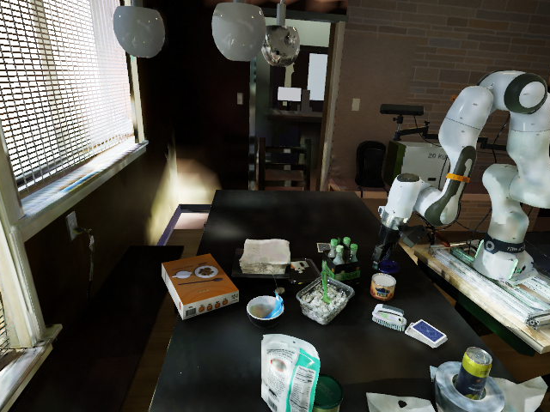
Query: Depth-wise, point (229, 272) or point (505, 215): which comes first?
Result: Point (505, 215).
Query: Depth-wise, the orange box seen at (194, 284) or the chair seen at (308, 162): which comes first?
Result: The orange box.
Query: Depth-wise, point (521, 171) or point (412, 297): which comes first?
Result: Point (521, 171).
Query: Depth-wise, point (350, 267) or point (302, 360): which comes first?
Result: Point (302, 360).
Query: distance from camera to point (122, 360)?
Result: Approx. 1.28 m.
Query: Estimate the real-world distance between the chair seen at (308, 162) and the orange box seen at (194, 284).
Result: Approx. 1.62 m.
